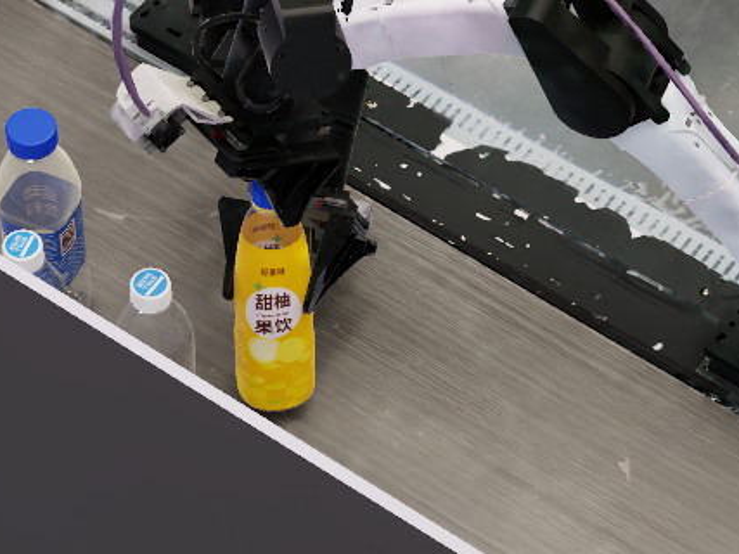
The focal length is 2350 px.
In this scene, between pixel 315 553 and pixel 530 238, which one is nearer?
pixel 315 553

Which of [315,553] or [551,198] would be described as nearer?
[315,553]

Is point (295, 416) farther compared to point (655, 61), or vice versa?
point (295, 416)

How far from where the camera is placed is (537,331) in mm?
1977

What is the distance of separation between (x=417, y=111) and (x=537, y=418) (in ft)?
1.105

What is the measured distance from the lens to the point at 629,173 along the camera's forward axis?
2079 millimetres

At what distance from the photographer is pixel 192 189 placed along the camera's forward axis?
6.749ft

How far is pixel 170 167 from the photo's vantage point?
207.2 centimetres

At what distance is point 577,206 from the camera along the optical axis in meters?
2.051

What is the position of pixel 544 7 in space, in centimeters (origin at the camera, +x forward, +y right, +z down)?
(168.5, 12.5, -19.3)

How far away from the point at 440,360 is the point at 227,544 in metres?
1.083

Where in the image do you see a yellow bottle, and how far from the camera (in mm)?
[265,369], 1863 mm

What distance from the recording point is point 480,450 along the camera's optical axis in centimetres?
190.2

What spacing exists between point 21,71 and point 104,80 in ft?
0.249

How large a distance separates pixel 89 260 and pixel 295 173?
0.340 m

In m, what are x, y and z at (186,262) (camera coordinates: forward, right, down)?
(2.008, -0.156, -0.013)

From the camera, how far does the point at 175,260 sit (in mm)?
2009

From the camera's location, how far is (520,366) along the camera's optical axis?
6.413 feet
